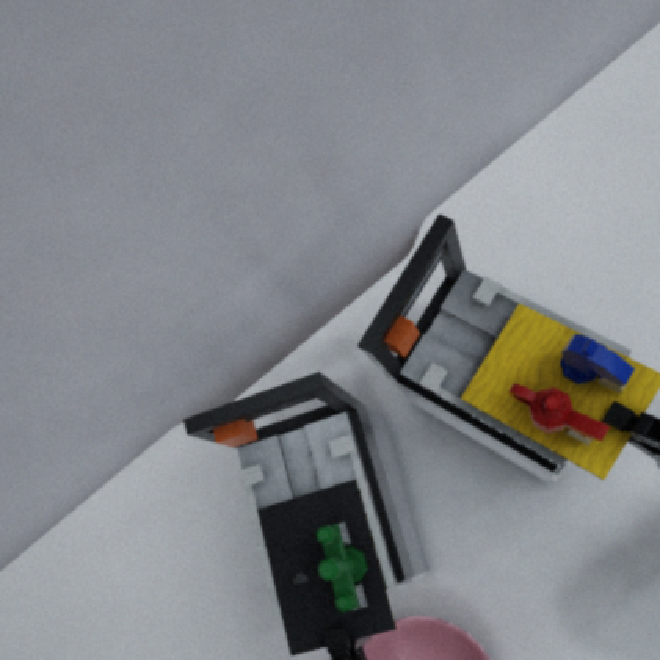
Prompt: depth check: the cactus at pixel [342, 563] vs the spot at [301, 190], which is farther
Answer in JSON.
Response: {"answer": "spot at [301, 190]"}

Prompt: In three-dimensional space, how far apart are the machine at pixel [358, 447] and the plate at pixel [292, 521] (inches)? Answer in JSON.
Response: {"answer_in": 3.5}

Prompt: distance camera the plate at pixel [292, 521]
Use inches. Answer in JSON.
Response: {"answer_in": 23.0}

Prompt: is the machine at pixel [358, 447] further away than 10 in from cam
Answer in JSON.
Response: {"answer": true}

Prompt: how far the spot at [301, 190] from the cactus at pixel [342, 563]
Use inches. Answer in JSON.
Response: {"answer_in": 13.4}

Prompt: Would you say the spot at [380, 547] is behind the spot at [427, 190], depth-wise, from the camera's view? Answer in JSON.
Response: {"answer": false}

